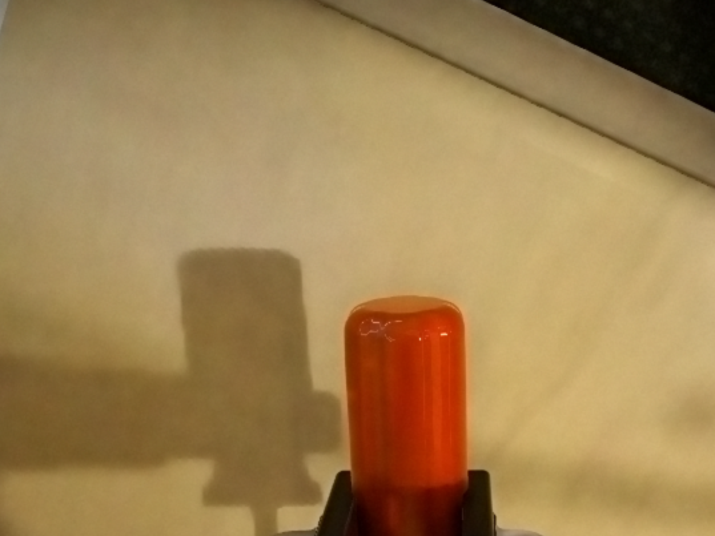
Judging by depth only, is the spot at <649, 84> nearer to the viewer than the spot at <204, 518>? yes
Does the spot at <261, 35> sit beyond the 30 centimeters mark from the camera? no
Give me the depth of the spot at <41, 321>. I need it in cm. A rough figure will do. Looks like 24 centimeters.
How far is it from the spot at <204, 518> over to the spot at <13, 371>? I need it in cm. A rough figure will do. Roughly 8 centimeters.
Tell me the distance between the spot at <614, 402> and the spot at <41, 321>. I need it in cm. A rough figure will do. 19 centimeters
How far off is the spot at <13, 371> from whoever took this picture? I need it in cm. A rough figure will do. About 25 centimeters from the camera.
